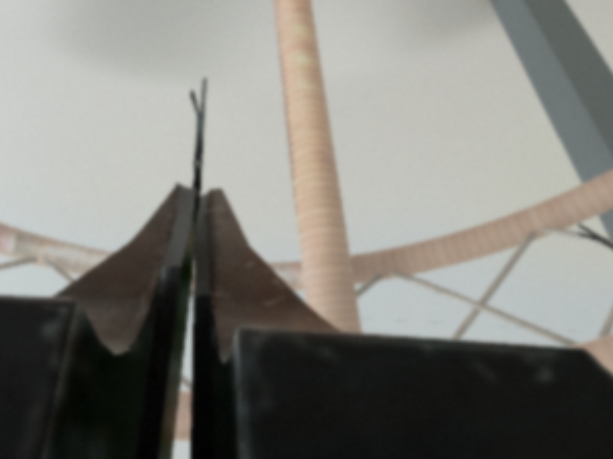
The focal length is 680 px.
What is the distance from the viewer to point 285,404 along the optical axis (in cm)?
3.5

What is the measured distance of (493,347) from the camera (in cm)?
3.8

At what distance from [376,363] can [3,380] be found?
1.9cm

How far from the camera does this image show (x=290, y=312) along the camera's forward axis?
8.6 cm

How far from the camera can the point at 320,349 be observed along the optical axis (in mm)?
36

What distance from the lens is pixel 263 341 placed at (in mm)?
36

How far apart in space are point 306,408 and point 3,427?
1.4 centimetres

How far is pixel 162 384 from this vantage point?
0.088 meters

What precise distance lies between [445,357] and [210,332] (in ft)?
0.184

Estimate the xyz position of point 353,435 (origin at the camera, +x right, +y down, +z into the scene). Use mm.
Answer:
(2, 10, 34)

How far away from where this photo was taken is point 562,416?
0.037 meters

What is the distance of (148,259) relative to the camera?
0.332 ft

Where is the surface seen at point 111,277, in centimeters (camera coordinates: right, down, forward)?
(-2.7, 0.7, 9.3)

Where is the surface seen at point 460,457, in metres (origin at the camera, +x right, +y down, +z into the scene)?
(0.007, 0.011, 0.035)

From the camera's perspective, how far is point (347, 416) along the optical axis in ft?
0.114
